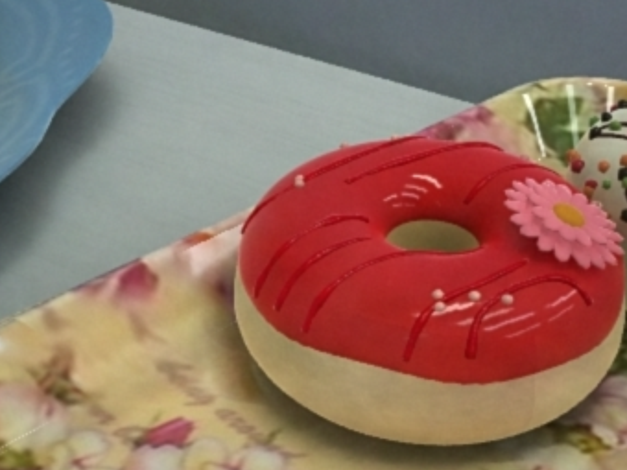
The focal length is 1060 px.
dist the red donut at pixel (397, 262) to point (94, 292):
5.4 centimetres
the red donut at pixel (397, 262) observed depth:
16.1 centimetres
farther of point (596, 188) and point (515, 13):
point (515, 13)
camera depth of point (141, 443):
16.8 centimetres
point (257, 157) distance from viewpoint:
26.2 centimetres
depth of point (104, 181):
25.1 centimetres
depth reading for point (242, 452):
16.6 centimetres
